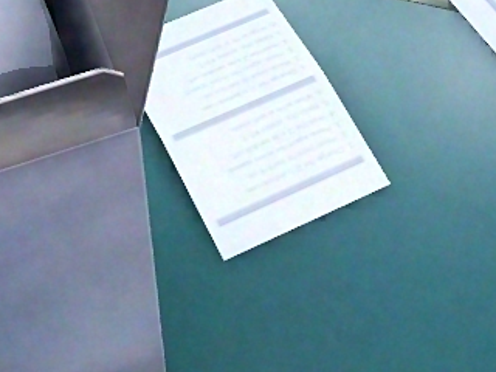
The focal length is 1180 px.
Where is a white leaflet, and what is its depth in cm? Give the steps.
Location: (250, 137)
Endpoints: (172, 159), (326, 78)
Apparent size = √((326 − 172)² + (159 − 78)²) = 174 px
True size ≈ 5.7 cm
Distance from the camera = focal length × true size / apparent size = 1180 × 5.7 / 174 = 38.7 cm
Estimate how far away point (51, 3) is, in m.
0.246
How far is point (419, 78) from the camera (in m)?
0.383
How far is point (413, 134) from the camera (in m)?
0.371
